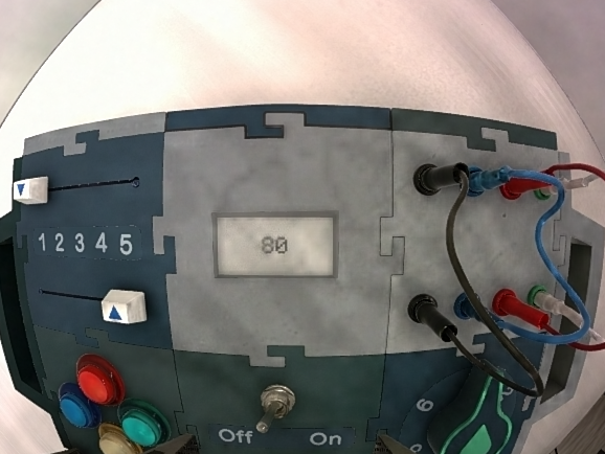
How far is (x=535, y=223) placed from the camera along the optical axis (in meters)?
0.129

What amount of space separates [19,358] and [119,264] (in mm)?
131

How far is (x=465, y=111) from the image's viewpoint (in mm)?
213

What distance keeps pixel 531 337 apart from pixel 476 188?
0.223ft

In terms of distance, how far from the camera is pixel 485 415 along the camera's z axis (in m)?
0.113

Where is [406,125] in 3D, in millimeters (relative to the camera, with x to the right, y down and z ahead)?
(45, -45, 127)

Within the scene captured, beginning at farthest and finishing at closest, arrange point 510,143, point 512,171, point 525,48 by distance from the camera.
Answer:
point 525,48
point 510,143
point 512,171

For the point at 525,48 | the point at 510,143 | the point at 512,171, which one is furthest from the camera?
the point at 525,48

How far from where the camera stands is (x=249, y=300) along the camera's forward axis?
0.131 m

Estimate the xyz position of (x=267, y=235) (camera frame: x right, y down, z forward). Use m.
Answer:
(-0.015, 0.004, 0.131)

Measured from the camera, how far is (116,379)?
131 mm

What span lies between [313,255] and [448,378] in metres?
0.093

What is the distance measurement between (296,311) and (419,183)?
0.247ft

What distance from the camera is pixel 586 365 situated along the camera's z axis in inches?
8.80

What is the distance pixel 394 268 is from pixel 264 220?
59 mm

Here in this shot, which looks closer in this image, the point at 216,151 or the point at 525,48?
the point at 216,151

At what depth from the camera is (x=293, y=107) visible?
0.127 m

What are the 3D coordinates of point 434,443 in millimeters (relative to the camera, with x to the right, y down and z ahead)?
(67, 109, 122)

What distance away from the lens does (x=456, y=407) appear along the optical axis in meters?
0.126

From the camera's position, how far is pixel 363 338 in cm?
13.2

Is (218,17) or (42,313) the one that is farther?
(218,17)

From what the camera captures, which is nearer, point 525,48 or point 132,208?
point 132,208

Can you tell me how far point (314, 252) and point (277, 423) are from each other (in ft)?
0.290
